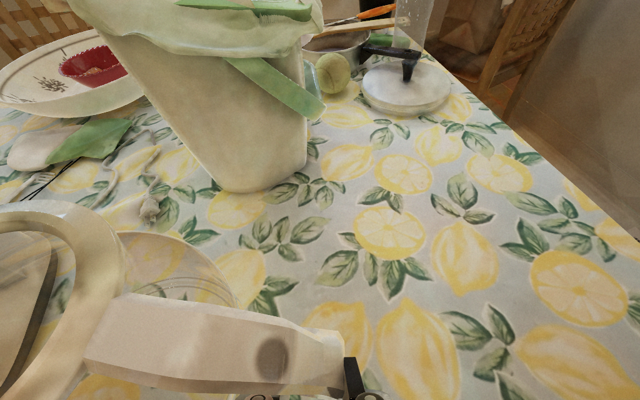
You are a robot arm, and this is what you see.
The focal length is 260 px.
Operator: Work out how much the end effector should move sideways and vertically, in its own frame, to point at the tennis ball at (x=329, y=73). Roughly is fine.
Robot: It's 2cm to the right and 35cm up.
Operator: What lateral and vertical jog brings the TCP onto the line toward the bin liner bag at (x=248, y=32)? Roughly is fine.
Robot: Approximately 5cm to the left and 22cm up.
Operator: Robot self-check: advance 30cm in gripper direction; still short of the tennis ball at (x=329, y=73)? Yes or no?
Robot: No
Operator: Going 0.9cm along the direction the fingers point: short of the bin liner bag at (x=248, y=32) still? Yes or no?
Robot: Yes
